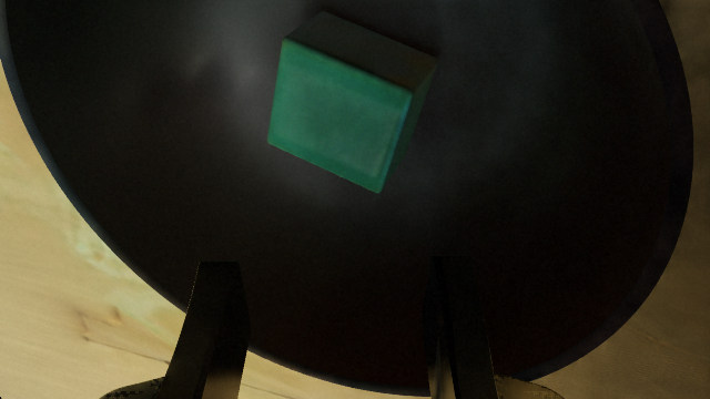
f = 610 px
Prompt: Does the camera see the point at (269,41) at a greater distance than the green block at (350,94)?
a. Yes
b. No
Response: a. Yes

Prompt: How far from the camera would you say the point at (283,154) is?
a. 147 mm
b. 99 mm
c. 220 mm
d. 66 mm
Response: c. 220 mm

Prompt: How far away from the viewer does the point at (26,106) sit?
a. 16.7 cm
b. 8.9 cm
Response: a. 16.7 cm

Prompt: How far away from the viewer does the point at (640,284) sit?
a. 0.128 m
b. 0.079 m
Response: a. 0.128 m

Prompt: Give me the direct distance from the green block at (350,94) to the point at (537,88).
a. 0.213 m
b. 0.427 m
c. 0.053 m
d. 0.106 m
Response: c. 0.053 m

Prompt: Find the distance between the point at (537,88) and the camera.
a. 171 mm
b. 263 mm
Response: a. 171 mm

